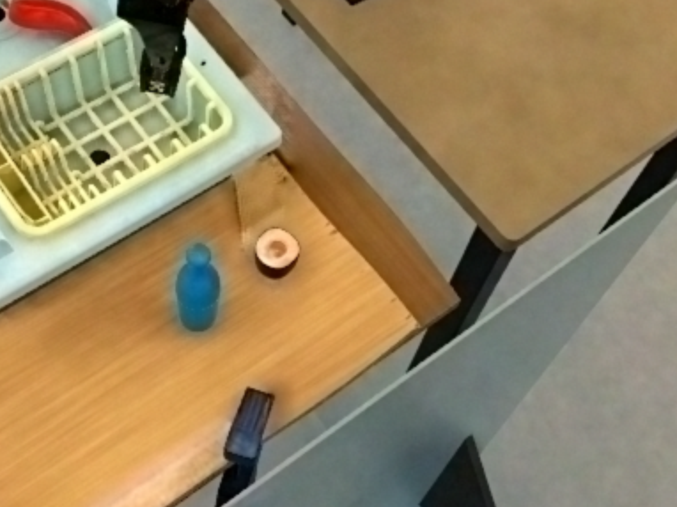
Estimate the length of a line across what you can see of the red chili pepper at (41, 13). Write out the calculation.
Physical span: about 7.3 cm
Edges: (3, 6), (90, 24)
Span in the image = sqrt((90 - 3)^2 + (24 - 6)^2) = 89 px
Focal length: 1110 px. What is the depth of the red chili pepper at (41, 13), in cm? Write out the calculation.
Distance from the camera = focal length * physical span / span in the image = 1110 * 7.3 / 89 = 91.0 cm
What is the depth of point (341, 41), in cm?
104.0
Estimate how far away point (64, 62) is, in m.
0.867
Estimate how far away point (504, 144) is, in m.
1.005
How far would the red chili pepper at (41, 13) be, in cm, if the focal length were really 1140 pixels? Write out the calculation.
Distance from the camera = focal length * physical span / span in the image = 1140 * 7.3 / 89 = 93.5 cm
